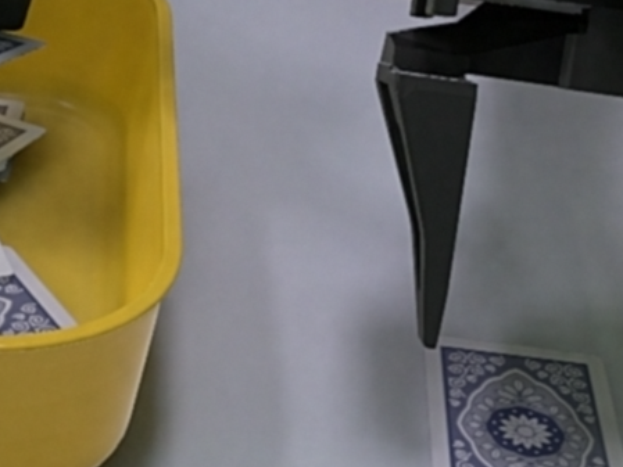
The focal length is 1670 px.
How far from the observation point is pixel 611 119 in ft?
2.21

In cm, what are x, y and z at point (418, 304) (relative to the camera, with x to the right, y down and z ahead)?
(2.9, 1.9, 45.9)

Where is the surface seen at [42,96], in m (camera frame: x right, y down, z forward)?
(-0.100, -0.051, 0.613)

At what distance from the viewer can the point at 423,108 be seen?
41.7 centimetres

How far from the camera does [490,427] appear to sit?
49.1 cm

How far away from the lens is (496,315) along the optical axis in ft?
1.78

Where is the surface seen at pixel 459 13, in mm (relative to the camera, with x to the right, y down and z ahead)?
(66, -99, 746)

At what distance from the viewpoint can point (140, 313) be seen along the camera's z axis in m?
0.41

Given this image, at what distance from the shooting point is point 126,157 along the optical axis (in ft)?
1.88

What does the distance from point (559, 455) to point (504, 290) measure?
8.6 centimetres

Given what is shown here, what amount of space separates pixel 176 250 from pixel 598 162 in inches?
9.95

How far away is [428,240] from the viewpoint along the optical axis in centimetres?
43.5

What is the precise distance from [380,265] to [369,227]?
23mm

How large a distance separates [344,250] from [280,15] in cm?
18.4

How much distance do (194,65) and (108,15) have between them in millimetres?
77

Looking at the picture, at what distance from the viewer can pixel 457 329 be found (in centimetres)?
53.4

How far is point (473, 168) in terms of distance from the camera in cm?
62.5
